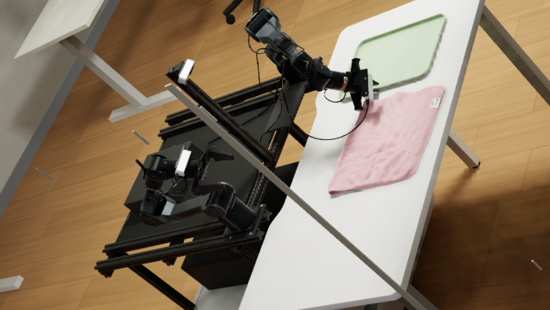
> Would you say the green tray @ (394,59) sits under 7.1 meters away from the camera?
Yes.
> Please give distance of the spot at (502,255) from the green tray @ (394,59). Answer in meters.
0.79
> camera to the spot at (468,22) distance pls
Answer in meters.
3.26
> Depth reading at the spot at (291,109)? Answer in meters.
3.55
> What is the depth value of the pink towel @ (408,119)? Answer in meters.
3.13
